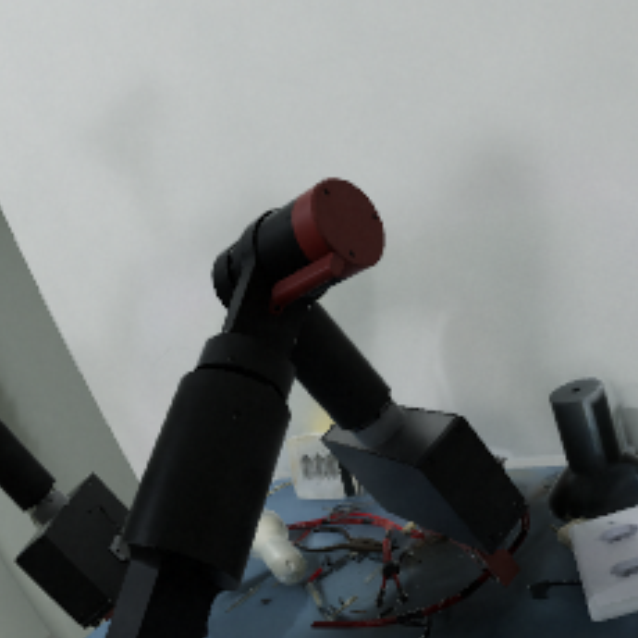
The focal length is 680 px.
> What's the as-the-crow-flies distance from the surface at (259, 389) to the black cylindrical stand @ (581, 495)? Reply in plain English.
Best guess: 38.5 centimeters.
> From where the camera stands, is the surface at (420, 503) or the black cylindrical stand @ (581, 495) closer? Reply in plain English.
Looks like the surface at (420, 503).
> How far is the red wire @ (339, 625) from me, looking through this camera? Reply in plain English.
Close to 51.4 centimeters.
> Quick one: depth of the surface at (187, 439)? Reply in plain English.
Close to 29.6 centimeters.
> Along the optical axis, what's the offset from the surface at (212, 398) to the surface at (375, 542)? Reply in plain English.
Depth difference is 36.2 centimeters.
